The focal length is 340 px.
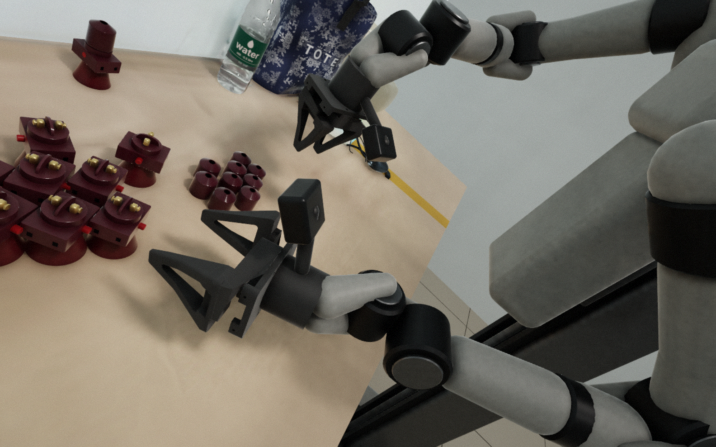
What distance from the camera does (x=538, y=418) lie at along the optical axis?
317mm

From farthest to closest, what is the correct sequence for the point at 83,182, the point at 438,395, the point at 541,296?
the point at 438,395 → the point at 541,296 → the point at 83,182

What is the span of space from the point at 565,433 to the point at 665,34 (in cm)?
55.9

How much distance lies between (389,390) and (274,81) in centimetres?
77.2

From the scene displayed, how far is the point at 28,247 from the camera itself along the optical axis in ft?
0.989

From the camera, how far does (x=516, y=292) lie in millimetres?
477

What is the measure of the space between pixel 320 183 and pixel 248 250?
0.136m

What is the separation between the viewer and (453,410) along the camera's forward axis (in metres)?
0.653

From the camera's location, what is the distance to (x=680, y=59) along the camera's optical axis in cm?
49.3

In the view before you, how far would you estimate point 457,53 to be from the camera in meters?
0.493

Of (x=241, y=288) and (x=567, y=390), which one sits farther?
(x=567, y=390)

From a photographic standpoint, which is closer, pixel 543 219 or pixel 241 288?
pixel 241 288

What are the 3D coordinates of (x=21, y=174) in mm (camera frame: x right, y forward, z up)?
(-291, 297, 42)

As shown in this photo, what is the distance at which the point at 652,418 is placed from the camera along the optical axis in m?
0.337

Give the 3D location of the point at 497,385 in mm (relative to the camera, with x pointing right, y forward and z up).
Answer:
(128, 315, -149)

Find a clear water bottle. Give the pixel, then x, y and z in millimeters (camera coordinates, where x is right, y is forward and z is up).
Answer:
(240, 72), at (-231, 674, 297)

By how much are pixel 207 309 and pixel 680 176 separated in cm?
38.2

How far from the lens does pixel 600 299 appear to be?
1.592 ft
